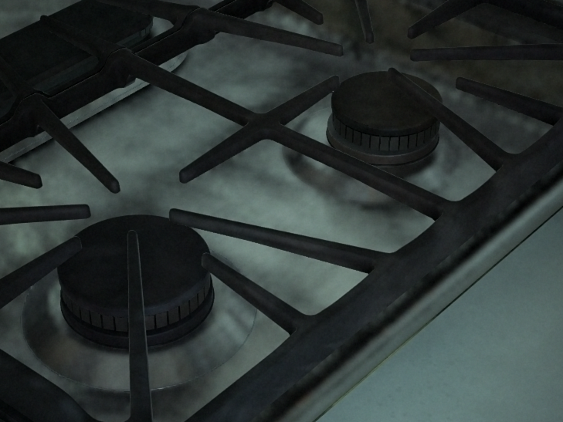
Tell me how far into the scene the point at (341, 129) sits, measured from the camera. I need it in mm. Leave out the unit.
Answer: 908
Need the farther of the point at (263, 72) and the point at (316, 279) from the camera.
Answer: point at (263, 72)
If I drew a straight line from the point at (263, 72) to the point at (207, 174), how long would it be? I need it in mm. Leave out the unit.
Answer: 144
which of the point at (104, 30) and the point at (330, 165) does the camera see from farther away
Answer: point at (104, 30)
